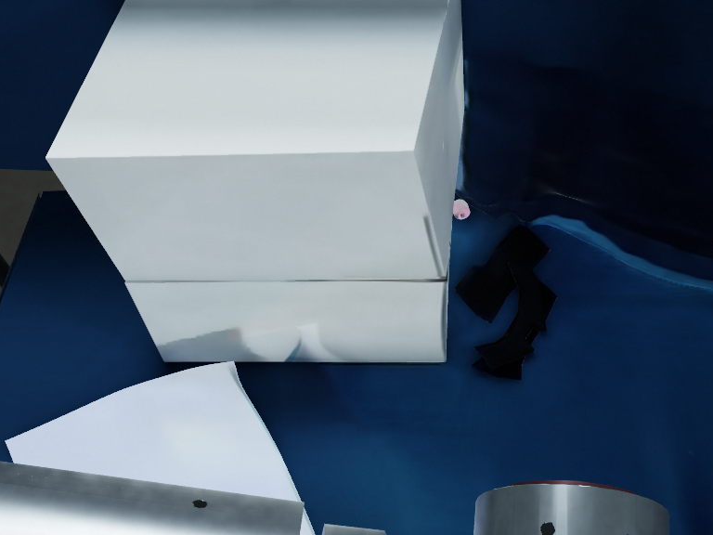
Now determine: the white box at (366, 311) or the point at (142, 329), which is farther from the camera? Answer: the point at (142, 329)
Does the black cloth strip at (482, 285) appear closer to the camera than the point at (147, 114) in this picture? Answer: nope
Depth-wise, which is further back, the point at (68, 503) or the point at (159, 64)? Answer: the point at (159, 64)
